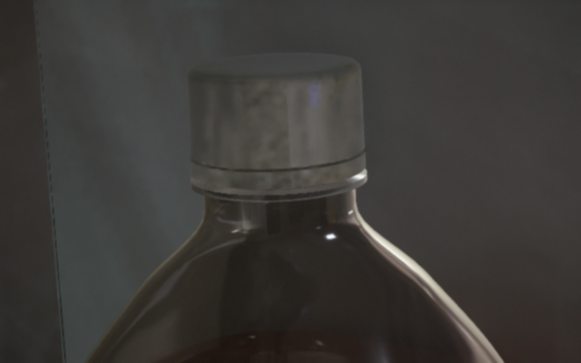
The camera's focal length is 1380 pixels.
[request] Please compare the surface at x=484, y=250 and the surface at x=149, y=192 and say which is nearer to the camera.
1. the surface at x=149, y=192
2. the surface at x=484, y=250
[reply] 2.
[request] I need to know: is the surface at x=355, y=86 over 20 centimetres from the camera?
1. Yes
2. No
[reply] 1.
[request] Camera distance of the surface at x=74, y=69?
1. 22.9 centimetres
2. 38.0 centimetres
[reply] 2.
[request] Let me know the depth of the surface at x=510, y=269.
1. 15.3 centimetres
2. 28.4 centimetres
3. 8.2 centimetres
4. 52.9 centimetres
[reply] 2.
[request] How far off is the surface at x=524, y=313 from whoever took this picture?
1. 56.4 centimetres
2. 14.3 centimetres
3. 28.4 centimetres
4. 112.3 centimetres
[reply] 3.
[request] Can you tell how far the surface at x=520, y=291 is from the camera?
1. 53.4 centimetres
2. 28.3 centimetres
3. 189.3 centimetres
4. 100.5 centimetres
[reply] 2.
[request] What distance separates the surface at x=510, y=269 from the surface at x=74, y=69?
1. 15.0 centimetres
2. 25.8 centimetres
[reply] 1.
